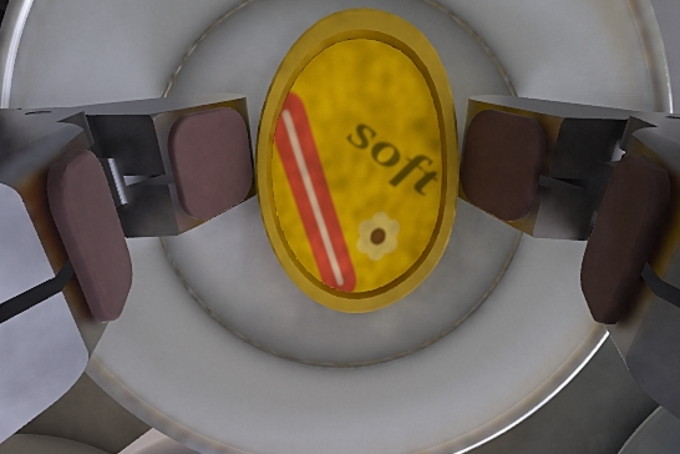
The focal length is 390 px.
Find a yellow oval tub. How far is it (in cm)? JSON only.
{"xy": [334, 222], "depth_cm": 13.6}
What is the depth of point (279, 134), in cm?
12.8
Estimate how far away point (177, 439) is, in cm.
11.9
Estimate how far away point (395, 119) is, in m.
0.128
